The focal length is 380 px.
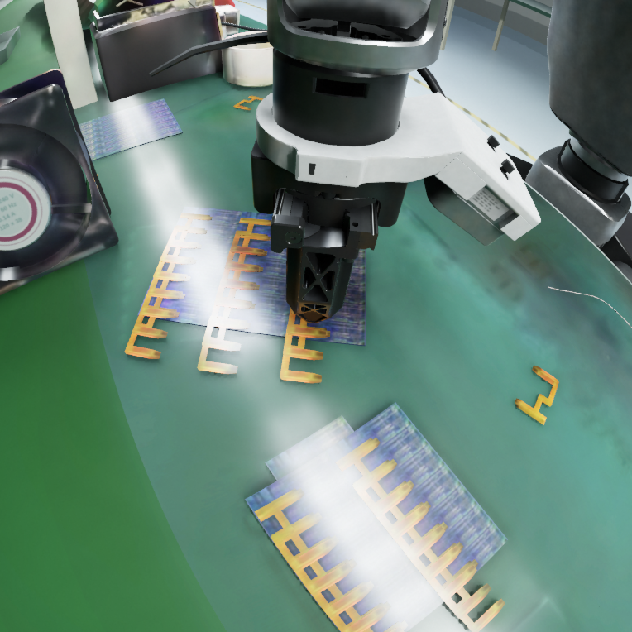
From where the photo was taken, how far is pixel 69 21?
0.27 metres

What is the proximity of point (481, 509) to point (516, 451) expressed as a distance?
1.60 inches

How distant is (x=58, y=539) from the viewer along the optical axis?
0.14m

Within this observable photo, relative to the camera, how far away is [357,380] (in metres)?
0.20

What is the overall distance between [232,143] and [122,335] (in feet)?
0.68

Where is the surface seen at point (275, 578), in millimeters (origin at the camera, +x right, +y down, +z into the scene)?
(-16, 119, 143)

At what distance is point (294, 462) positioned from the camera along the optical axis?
17.3cm

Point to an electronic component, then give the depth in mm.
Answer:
[230, 272], 232 mm

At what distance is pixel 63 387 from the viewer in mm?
180

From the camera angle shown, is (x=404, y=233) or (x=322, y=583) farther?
(x=404, y=233)

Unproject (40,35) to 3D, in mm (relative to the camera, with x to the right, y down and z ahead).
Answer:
(-737, -738, 626)

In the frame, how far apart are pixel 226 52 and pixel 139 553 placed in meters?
0.47

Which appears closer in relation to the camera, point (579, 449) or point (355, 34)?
point (355, 34)

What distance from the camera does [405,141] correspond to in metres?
0.12

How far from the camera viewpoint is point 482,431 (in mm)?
189

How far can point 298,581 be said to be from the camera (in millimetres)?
144

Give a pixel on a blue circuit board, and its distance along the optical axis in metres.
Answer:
[122,123], 0.330 metres

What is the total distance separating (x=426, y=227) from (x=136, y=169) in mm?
247

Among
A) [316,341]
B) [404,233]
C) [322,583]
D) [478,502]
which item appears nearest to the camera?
[322,583]

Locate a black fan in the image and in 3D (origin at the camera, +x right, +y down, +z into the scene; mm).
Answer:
(17,229), at (-185, -49, 180)
